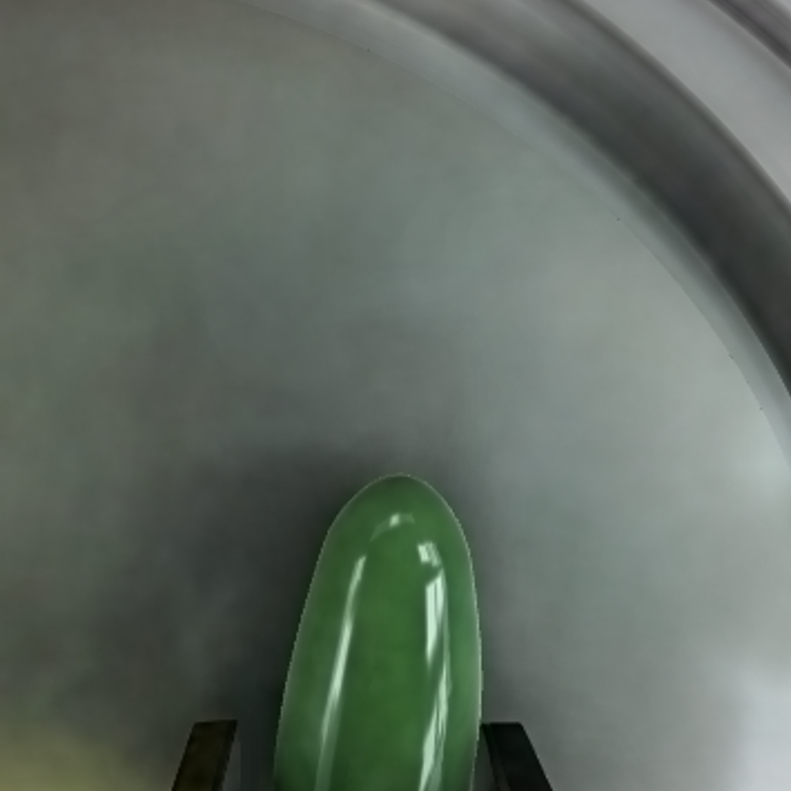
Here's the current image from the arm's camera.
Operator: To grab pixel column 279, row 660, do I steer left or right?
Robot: Left.
